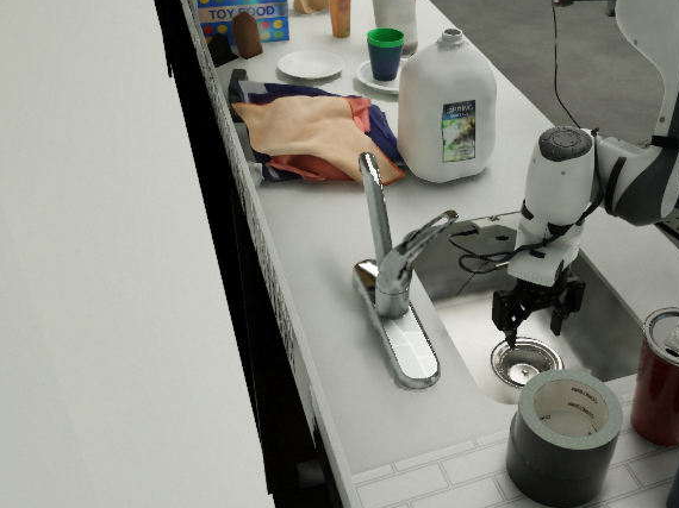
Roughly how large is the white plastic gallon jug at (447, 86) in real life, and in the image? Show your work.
True span ≈ 25.8 cm
Edges: (445, 181), (449, 27)
Span in pixels = √((449 - 445)² + (181 - 27)²) = 154 px
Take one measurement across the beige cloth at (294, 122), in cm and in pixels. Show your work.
True span ≈ 26.7 cm
Edges: (234, 103), (381, 150)
Span in pixels = √((381 - 234)² + (150 - 103)²) = 154 px
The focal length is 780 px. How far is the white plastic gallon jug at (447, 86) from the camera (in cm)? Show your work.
Depth = focal length × true span / span in pixels = 780 × 25.8 / 154 = 130.7 cm
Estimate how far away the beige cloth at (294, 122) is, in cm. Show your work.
Depth = focal length × true span / span in pixels = 780 × 26.7 / 154 = 135.2 cm
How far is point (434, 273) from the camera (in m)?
1.32
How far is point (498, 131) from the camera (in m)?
1.52
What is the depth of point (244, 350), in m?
2.02
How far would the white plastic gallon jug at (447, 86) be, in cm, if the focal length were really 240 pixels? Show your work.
Depth = focal length × true span / span in pixels = 240 × 25.8 / 154 = 40.2 cm
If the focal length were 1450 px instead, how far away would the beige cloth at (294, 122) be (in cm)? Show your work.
Depth = focal length × true span / span in pixels = 1450 × 26.7 / 154 = 251.4 cm
